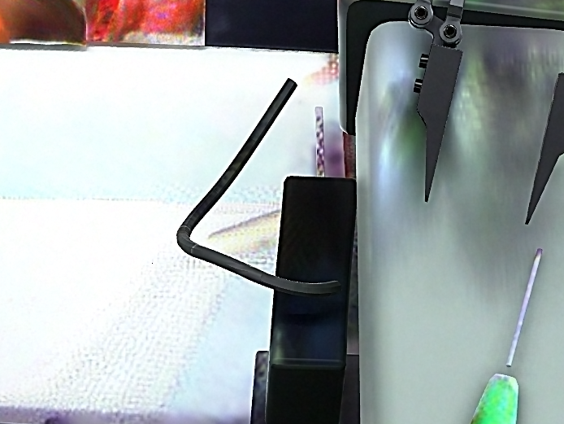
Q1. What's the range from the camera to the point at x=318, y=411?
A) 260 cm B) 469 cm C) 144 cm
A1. C)

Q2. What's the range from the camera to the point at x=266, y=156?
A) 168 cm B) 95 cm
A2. A)

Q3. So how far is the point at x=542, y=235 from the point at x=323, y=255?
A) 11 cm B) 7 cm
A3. A)

